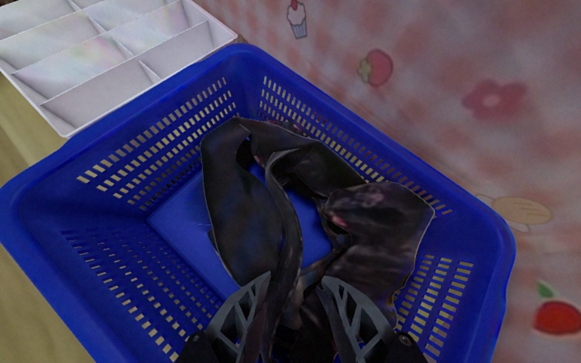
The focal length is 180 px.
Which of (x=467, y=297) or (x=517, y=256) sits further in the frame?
(x=517, y=256)

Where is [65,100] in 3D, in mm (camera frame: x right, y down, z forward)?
(-269, -96, 216)

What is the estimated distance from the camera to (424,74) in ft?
0.552

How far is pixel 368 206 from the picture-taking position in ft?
0.605

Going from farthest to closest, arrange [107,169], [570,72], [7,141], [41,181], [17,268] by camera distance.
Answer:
[7,141], [17,268], [107,169], [41,181], [570,72]

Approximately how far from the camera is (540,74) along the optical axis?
0.124 meters

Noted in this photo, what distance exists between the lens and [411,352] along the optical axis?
0.074 metres

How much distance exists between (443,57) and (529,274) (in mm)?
258

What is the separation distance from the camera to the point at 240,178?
21.7cm

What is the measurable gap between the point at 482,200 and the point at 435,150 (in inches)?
3.28

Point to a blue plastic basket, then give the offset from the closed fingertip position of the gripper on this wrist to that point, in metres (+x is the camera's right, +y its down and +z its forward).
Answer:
(32, 236), offset (-0.186, -0.041, -0.014)

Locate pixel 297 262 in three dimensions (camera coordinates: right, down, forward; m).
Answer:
(0.006, 0.070, 0.157)

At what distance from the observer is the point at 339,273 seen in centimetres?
16.9

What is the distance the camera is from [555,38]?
0.111 m

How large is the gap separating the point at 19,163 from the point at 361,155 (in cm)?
44.3

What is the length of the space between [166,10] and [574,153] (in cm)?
49.9

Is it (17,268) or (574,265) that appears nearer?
(574,265)

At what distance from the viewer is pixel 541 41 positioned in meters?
0.115
